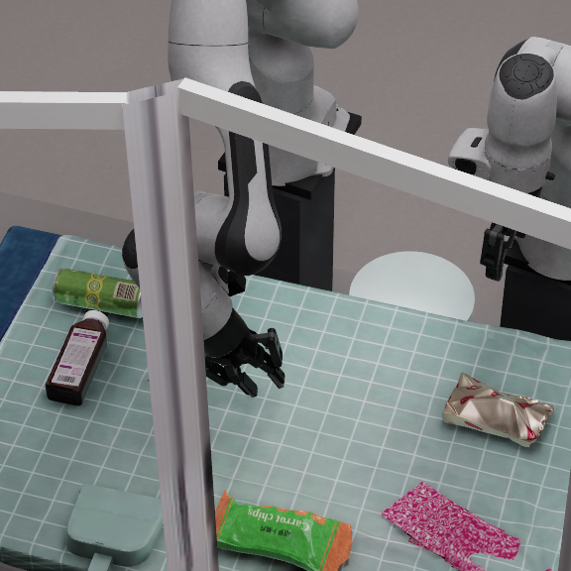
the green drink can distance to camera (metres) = 3.22
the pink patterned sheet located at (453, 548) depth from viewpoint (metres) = 2.92
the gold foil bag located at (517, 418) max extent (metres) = 0.14
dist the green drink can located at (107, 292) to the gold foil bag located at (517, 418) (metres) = 0.66
